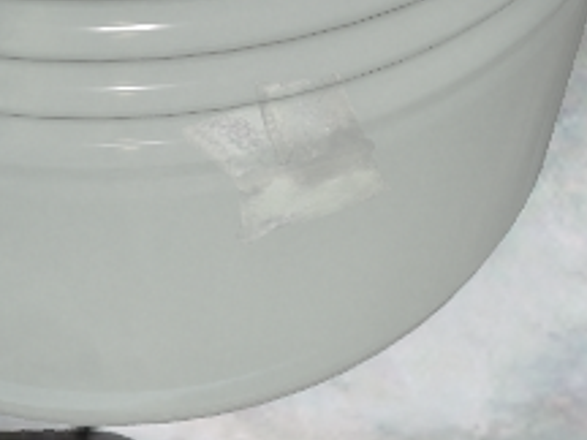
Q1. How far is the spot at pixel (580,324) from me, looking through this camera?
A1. Looks like 25.8 cm.

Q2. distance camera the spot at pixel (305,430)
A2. 24.6 cm from the camera.

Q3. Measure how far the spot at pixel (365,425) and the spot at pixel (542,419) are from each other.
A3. About 3.2 cm.

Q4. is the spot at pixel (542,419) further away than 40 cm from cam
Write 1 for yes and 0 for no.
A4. 0

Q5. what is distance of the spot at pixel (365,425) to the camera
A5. Its depth is about 24.5 cm.

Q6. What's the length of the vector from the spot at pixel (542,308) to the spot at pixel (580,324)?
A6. 0.8 cm or so.

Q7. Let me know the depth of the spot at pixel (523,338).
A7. The spot at pixel (523,338) sits about 25.6 cm away.

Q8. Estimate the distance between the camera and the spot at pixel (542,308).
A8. Somewhere near 26.0 cm.

